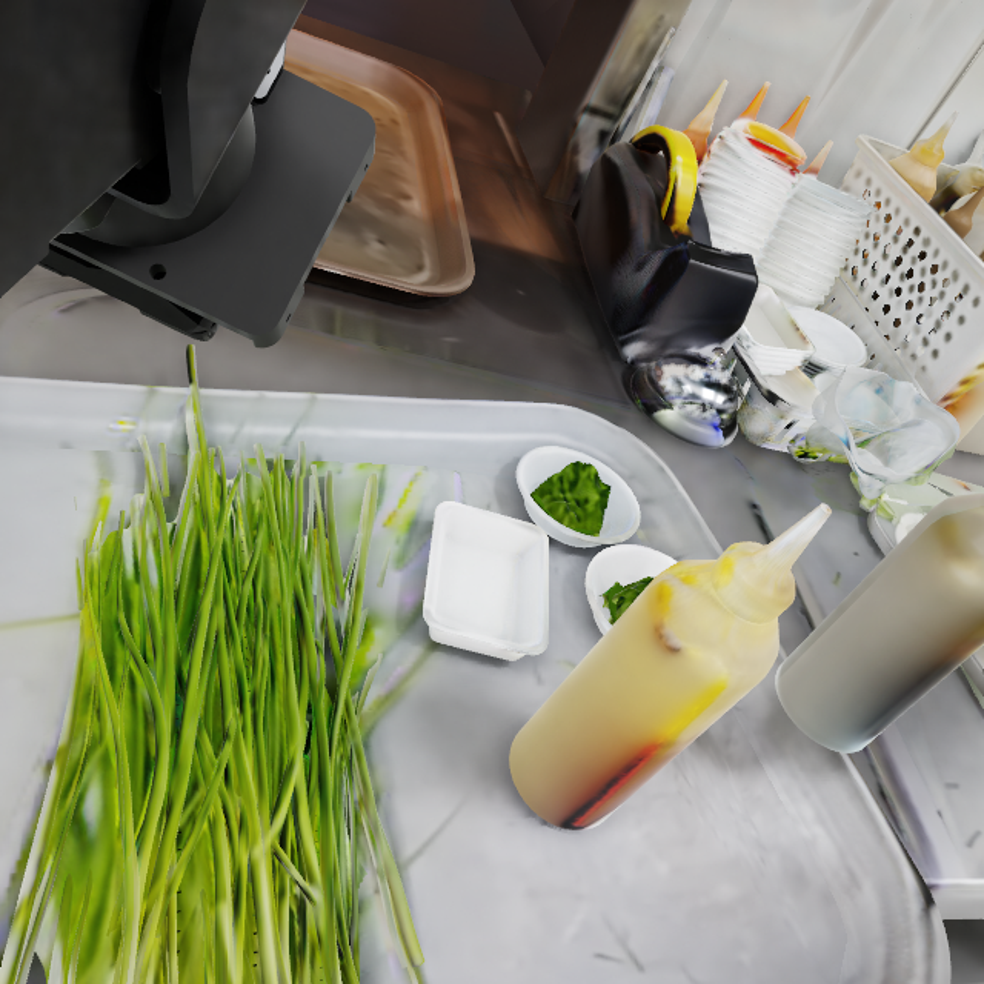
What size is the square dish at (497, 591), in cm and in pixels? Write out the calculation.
Actual span ≈ 6.1 cm
Edges: (427, 574), (548, 589)
Span in pixels = √((548 − 427)² + (589 − 574)²) = 122 px
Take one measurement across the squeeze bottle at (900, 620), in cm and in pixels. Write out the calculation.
Actual span ≈ 5.0 cm
Edges: (861, 581), (951, 671)
Span in pixels = √((951 − 861)² + (671 − 581)²) = 127 px
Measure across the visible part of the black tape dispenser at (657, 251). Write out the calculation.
Actual span ≈ 9.4 cm
Edges: (592, 279), (710, 229)
Span in pixels = √((710 − 592)² + (279 − 229)²) = 128 px
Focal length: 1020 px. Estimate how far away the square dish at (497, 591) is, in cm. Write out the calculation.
Distance = focal length × actual span ÷ span in pixels = 1020 × 6.1 ÷ 122 = 51.0 cm
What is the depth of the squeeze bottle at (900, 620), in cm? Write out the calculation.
Distance = focal length × actual span ÷ span in pixels = 1020 × 5.0 ÷ 127 = 40.2 cm
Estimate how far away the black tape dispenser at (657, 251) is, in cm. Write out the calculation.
Distance = focal length × actual span ÷ span in pixels = 1020 × 9.4 ÷ 128 = 74.9 cm
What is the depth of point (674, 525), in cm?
58.6
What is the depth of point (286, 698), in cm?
40.8
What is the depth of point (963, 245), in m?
0.751
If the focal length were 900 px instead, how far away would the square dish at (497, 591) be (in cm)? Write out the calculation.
Distance = focal length × actual span ÷ span in pixels = 900 × 6.1 ÷ 122 = 45.0 cm
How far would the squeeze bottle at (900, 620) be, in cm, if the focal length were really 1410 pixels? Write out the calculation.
Distance = focal length × actual span ÷ span in pixels = 1410 × 5.0 ÷ 127 = 55.5 cm
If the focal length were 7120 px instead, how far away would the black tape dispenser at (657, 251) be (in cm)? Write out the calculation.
Distance = focal length × actual span ÷ span in pixels = 7120 × 9.4 ÷ 128 = 522.9 cm
